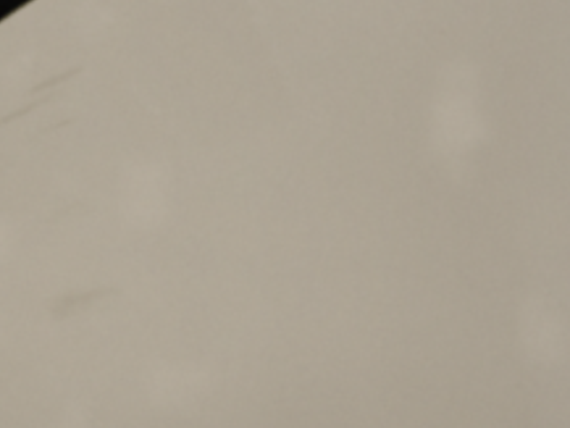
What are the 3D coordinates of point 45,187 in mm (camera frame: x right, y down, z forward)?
(-17, -2, 135)

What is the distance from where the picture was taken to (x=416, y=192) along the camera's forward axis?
0.402 feet

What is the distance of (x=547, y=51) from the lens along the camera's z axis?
0.443ft

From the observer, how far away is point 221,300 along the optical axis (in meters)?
0.120

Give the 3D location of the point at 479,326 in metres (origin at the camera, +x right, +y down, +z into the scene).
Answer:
(0.012, 0.007, 0.115)

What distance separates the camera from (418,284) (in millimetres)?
117

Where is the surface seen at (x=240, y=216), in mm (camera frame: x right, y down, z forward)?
(-3, 0, 124)

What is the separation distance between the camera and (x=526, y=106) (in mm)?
129

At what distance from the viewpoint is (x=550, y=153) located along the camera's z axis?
12.6 cm

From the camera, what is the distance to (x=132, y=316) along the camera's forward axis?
0.398 feet

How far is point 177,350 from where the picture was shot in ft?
0.388

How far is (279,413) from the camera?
4.47 inches
